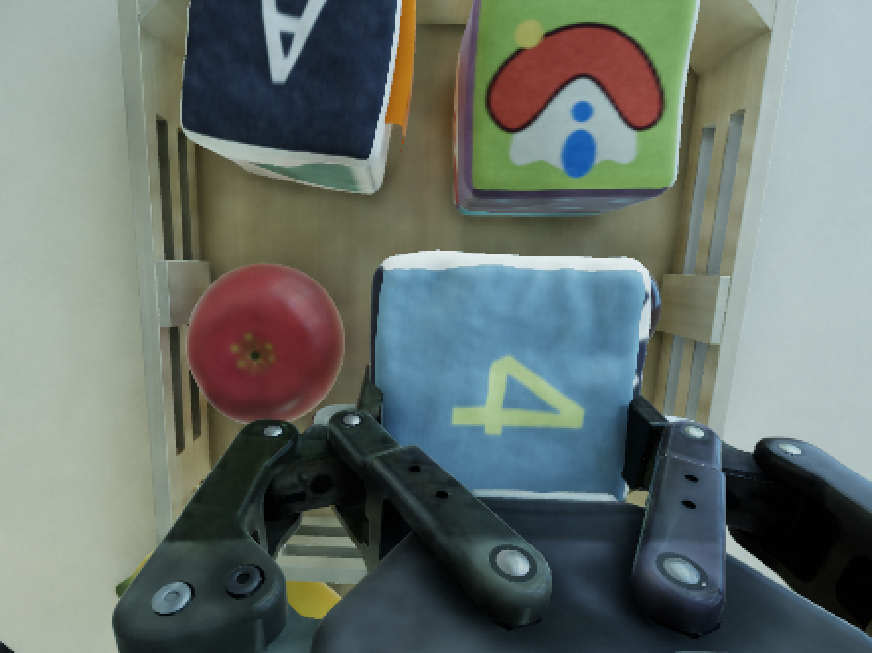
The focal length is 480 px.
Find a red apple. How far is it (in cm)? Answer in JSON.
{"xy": [261, 369], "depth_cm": 20.8}
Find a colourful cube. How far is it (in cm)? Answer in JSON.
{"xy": [582, 131], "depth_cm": 17.6}
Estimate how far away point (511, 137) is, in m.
0.178
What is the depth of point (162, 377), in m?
0.233
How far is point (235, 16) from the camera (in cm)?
17.3
